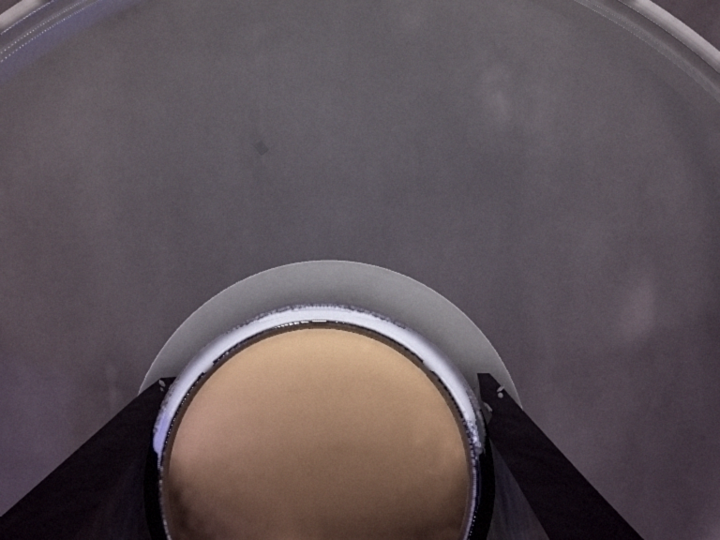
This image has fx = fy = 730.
**Is the point at <356, 315> less than 4 cm away from where the picture was taken? Write 1 for yes and 0 for no.**
0

**Tell me how far it is between the point at <236, 388> and the point at <356, 315>. Report lengths in centimeters.**
The estimated distance from the point at <356, 315> to the point at <236, 388> is 1.8 cm.

**Estimate how far from the lens the point at <610, 527> is. Report lengths in centimeters.**
The estimated depth of the point at <610, 527> from the camera is 8.0 cm.

**Which of these is closer to the viewer: the point at <236, 388> or the point at <187, 352>?**
Looking at the point at <236, 388> and the point at <187, 352>, the camera sits closer to the point at <236, 388>.

**How far into the scene is the point at <237, 353>, counting from the camera (centimeters)?**
The camera depth at the point at <237, 353> is 9.6 cm.

**If I'm looking through this camera, how far away is the point at <127, 494> (centimeters)?**
Along the camera's viewing axis, the point at <127, 494> is 9.1 cm out.

**i need the depth for the point at <299, 442>
Report lengths in centimeters.**
The photo places the point at <299, 442> at a depth of 9.1 cm.

